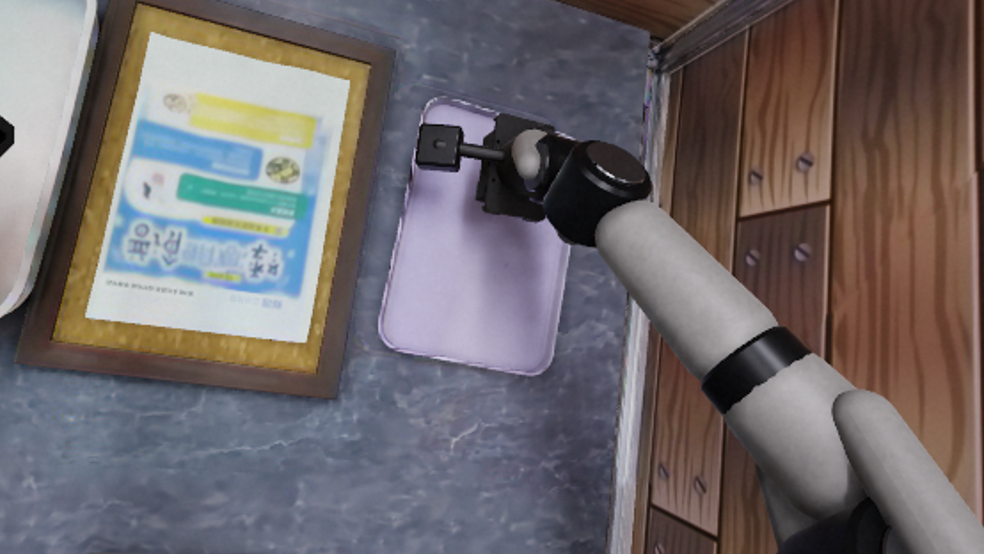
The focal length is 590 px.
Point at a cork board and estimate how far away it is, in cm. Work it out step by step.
Location: (267, 36)
Edges: (174, 381), (271, 14)
Size in pixels = √((271 − 174)² + (381 − 14)²) = 380 px
Real size ≈ 40.2 cm
Distance = focal length × real size ÷ size in pixels = 590 × 40.2 ÷ 380 = 62.4 cm
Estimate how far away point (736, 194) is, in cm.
70.4
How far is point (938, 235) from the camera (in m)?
0.476
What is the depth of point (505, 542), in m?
0.679
